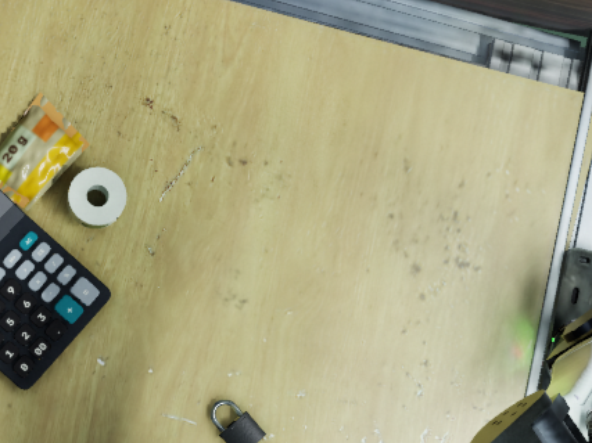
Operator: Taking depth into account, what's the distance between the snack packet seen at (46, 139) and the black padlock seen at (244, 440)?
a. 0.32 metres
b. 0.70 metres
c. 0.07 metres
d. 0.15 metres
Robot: a
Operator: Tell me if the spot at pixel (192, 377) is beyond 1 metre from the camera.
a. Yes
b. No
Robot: a
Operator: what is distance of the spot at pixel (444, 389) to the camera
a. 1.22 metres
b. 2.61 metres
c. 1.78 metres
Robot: c
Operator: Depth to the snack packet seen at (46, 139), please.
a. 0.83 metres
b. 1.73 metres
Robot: b
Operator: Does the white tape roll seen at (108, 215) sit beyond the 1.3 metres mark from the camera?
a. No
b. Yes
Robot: b
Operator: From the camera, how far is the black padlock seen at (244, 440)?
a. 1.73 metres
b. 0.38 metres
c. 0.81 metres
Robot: a
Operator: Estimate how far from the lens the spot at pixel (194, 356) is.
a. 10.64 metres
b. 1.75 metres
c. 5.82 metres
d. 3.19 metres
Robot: b
